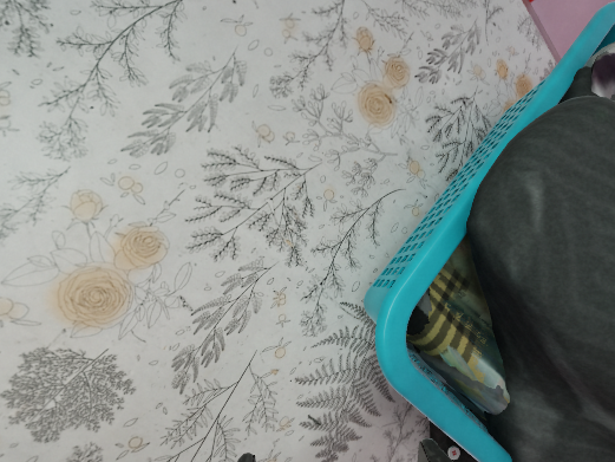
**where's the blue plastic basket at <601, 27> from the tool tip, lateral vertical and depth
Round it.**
Right 8 in / up 7 in / forward 7 in.

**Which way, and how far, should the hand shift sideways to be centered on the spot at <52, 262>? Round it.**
Left 7 in.

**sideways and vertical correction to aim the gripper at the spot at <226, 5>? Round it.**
Left 3 in / up 8 in.

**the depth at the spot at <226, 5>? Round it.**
Around 8 in.

